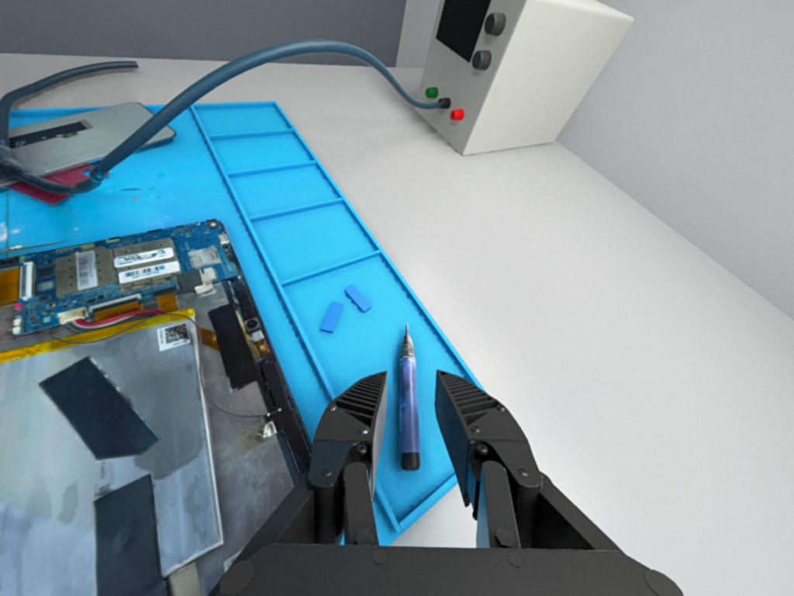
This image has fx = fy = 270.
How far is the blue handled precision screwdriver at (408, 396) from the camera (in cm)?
17.1
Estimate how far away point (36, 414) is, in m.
0.132
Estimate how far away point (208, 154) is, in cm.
27.5
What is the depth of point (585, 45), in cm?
33.9
